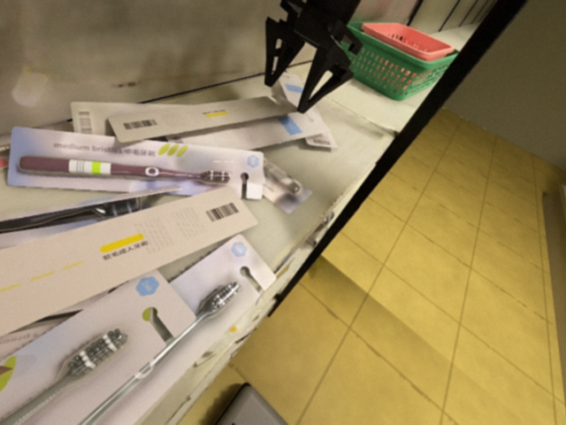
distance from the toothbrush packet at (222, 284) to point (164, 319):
2 inches.
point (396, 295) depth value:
67 inches.
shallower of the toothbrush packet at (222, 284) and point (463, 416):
The toothbrush packet at (222, 284).
